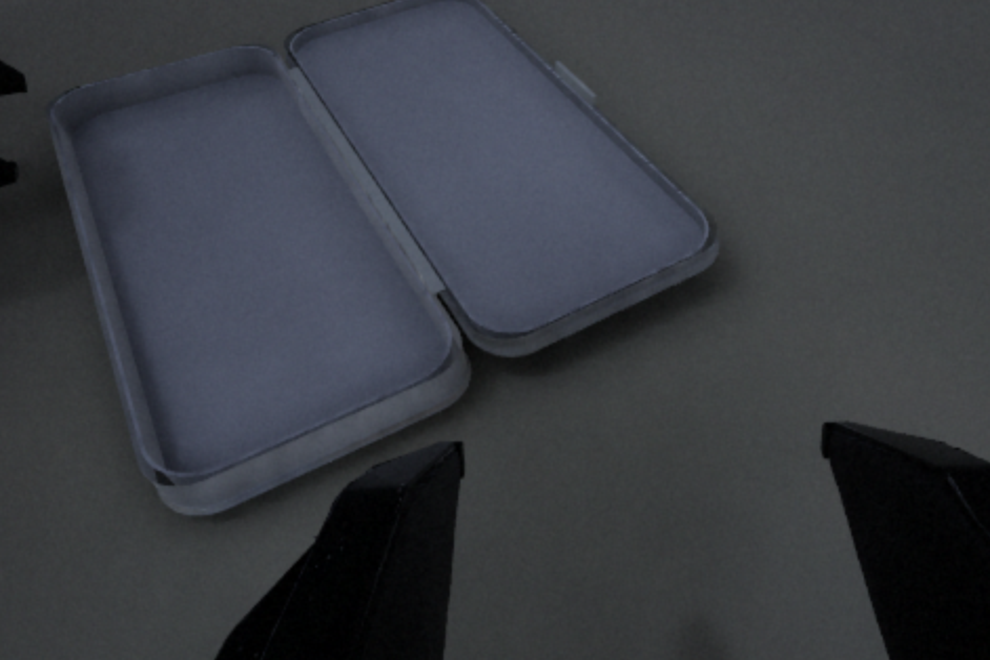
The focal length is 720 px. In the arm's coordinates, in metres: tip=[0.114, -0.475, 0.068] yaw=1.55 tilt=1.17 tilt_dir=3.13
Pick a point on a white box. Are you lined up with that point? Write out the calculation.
White box: at (232, 251)
Where the gripper would land if it went straight down: (627, 629)
Gap right in the picture: about -0.126 m
Gap up in the picture: about 0.131 m
Picture right, in the arm's axes = (cos(yaw), sin(yaw)) = (cos(1.55), sin(1.55)) = (0.021, 1.000)
Picture up, in the arm's axes = (-sin(yaw), cos(yaw)) = (-1.000, 0.021)
Move = gap right * picture right + gap up * picture up = -0.126 * (0.021, 1.000) + 0.131 * (-1.000, 0.021) = (-0.134, -0.123) m
New position = tip + move = (0.114, -0.475) + (-0.134, -0.123) = (-0.020, -0.598) m
Distance to move = sqrt((-0.134)^2 + (-0.123)^2) = 0.182 m
Lined up (within 0.02 m)? 0.182 >= 0.02, so no
